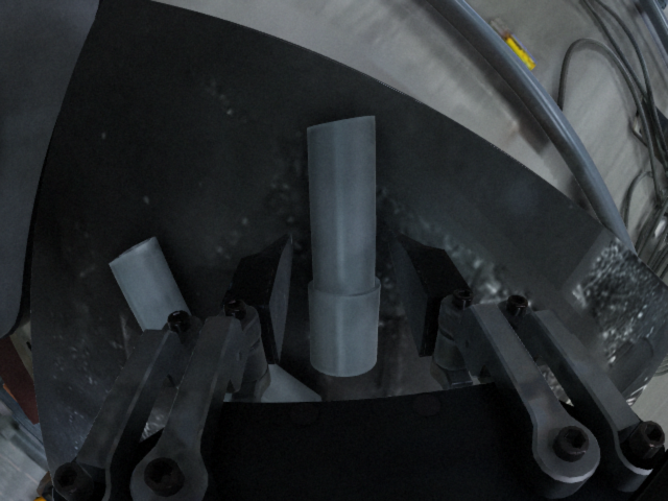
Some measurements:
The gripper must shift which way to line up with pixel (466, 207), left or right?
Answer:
Right
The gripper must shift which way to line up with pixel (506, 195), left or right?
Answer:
Right
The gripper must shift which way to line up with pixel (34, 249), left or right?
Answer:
Left
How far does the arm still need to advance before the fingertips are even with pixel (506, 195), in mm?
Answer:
14 millimetres
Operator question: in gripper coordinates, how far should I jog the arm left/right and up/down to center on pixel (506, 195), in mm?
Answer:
79 millimetres to the right, then 15 millimetres up
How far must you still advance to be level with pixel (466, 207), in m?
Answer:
0.013 metres
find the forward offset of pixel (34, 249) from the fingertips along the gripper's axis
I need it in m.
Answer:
0.010 metres
